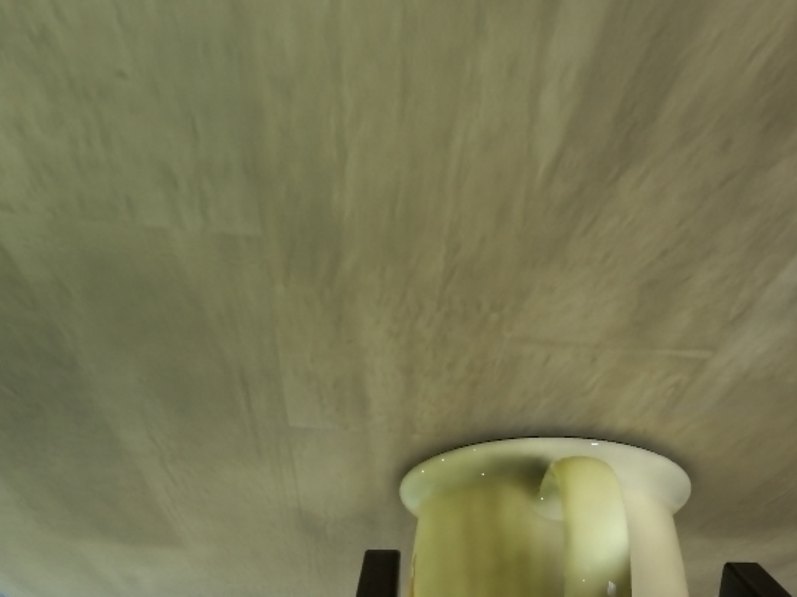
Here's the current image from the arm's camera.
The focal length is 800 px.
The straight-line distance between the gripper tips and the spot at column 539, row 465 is 6.5 cm.
